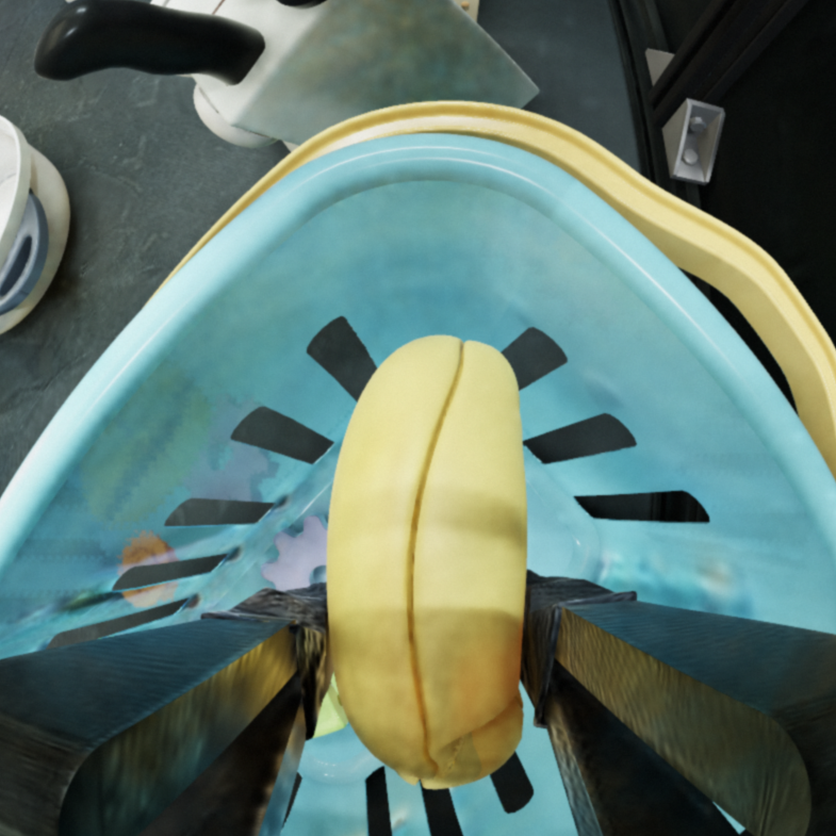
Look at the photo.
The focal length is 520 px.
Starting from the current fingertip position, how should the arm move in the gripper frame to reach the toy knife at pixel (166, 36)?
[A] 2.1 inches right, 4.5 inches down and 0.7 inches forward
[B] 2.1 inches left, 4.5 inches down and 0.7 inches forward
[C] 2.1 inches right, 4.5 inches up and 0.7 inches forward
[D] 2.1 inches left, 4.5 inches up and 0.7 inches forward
[D]
